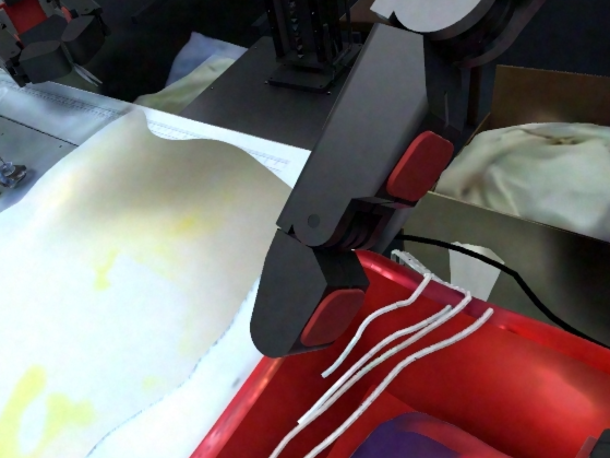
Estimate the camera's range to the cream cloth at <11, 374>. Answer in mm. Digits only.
370
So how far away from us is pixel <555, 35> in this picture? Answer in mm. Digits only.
1879
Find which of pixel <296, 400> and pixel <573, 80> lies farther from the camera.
pixel <573, 80>
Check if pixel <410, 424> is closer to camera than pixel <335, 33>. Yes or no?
yes
